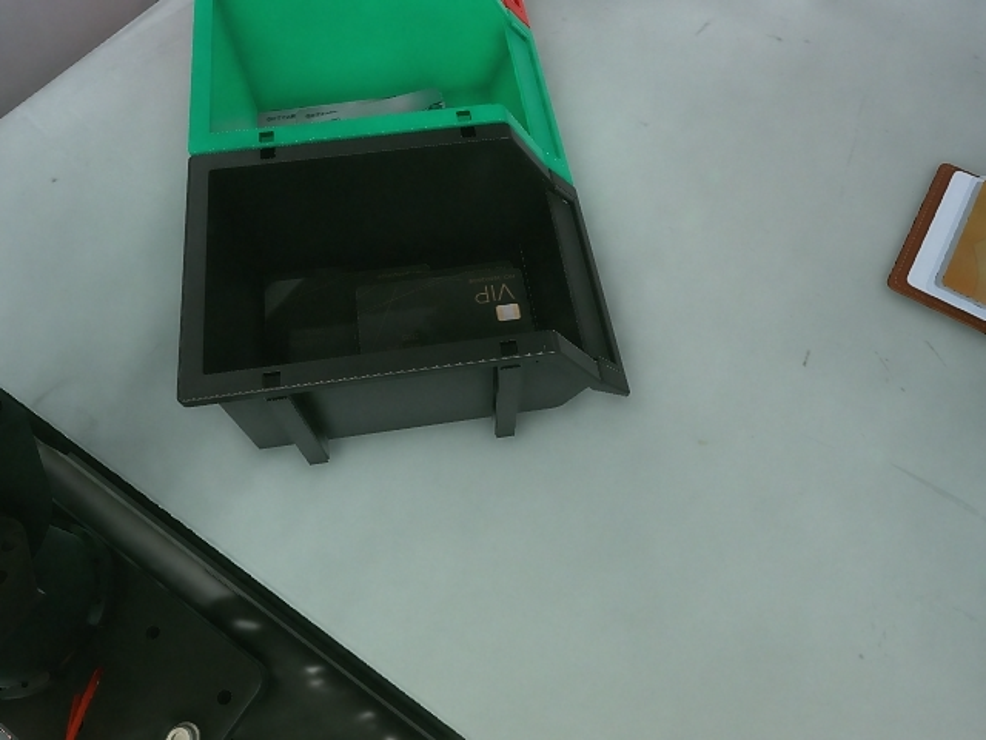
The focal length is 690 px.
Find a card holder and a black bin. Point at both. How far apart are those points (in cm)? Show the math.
Card holder: at (948, 213), depth ≈ 38.8 cm
Black bin: at (526, 219), depth ≈ 36.1 cm
Difference in the image plane ≈ 23.9 cm
Depth difference = 38.8 − 36.1 = 2.7 cm
Total distance = √(difference in the image plane² + depth difference²) = √(23.9² + 2.7²) = 24.1 cm
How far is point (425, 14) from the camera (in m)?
0.382
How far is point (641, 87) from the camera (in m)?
0.438
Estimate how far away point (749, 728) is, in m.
0.278
